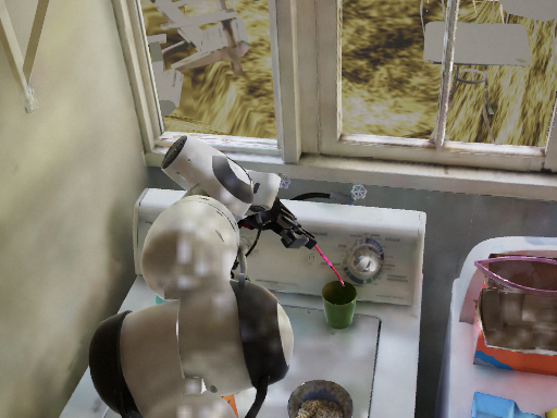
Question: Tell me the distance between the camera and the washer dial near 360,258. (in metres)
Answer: 1.44m.

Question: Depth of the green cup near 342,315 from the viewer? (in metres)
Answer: 1.40m.

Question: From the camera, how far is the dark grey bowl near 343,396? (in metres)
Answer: 1.25m.

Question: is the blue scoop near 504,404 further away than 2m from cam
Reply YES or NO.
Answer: NO.

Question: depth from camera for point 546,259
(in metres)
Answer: 1.25m.

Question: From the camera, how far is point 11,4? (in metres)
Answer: 1.15m.

